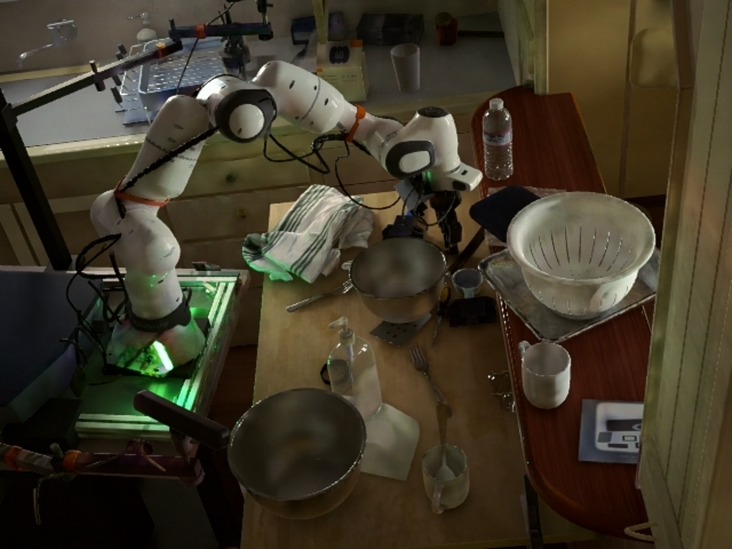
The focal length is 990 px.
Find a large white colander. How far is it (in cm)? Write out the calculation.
Position in the image: (598, 293)
Edges: (527, 284), (639, 209)
Size in the image = √((639 - 527)² + (284 - 209)²) = 135 px
True size ≈ 25.8 cm
Depth = focal length · true size / size in the image = 990 · 25.8 / 135 = 189.2 cm
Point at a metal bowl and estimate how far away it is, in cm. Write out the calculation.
Position in the image: (309, 426)
Edges: (252, 498), (349, 401)
Size in the image = √((349 - 252)² + (498 - 401)²) = 137 px
True size ≈ 25.4 cm
Depth = focal length · true size / size in the image = 990 · 25.4 / 137 = 183.5 cm
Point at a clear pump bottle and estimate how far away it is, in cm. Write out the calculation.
Position in the image: (343, 359)
Edges: (329, 375), (376, 366)
Size in the image = √((376 - 329)² + (375 - 366)²) = 48 px
True size ≈ 9.5 cm
Depth = focal length · true size / size in the image = 990 · 9.5 / 48 = 195.9 cm
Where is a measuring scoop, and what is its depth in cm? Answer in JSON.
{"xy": [487, 315], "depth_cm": 216.4}
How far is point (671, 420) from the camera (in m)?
1.372
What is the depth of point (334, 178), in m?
3.042
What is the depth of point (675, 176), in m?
1.185
